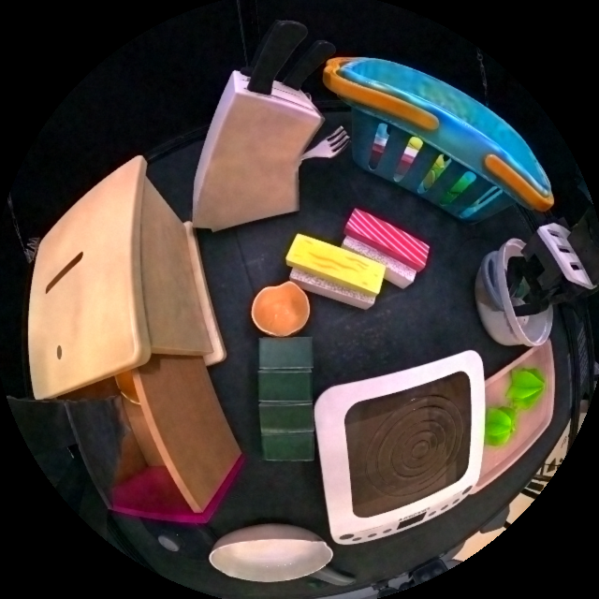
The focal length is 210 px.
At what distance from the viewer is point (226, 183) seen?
0.146 m

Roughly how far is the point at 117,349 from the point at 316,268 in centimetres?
13.4

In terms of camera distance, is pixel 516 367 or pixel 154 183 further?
pixel 154 183

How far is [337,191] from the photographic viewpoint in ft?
0.708

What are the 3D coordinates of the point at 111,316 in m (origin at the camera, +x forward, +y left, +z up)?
(0.070, 0.085, -0.008)

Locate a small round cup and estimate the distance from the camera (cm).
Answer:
[284, 302], 18.0 cm

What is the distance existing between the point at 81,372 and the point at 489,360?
339 mm

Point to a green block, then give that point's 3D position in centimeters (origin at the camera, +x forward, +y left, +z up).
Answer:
[279,357], at (13.6, 1.3, -3.8)

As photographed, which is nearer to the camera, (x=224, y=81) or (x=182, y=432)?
(x=182, y=432)

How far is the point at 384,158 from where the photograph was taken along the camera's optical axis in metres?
0.184

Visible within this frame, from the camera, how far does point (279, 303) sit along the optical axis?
0.589 ft

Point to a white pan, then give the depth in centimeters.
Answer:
(265, 537), 9.0 centimeters

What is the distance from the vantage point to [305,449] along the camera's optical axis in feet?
0.392

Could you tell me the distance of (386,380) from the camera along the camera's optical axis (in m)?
0.134

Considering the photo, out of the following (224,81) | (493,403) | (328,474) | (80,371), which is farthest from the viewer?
(224,81)

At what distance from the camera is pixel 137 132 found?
19.1 centimetres

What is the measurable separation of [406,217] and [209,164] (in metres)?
0.205

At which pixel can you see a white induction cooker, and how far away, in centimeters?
(378, 464), 11.6 centimeters

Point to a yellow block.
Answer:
(328, 263)

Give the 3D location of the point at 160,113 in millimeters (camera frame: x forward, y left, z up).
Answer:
(184, 211, 282)

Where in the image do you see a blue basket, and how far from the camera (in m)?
(453, 134), 0.099 m

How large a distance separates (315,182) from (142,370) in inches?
9.37

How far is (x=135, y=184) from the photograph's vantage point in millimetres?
91
